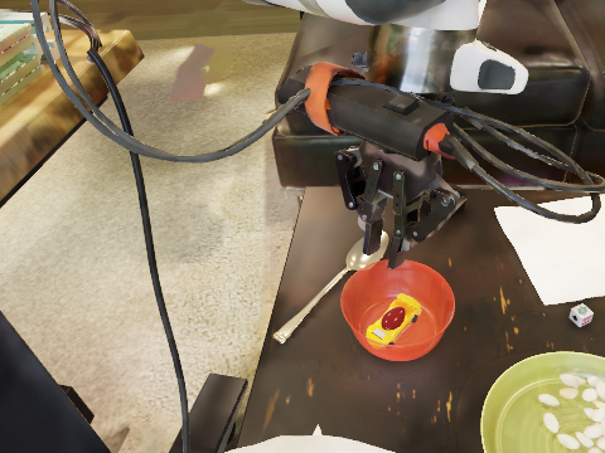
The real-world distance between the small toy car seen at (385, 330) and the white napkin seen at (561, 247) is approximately twenty-six centimetres.
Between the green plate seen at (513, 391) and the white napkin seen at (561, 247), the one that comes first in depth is the green plate.
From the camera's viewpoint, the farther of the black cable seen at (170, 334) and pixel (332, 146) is pixel (332, 146).
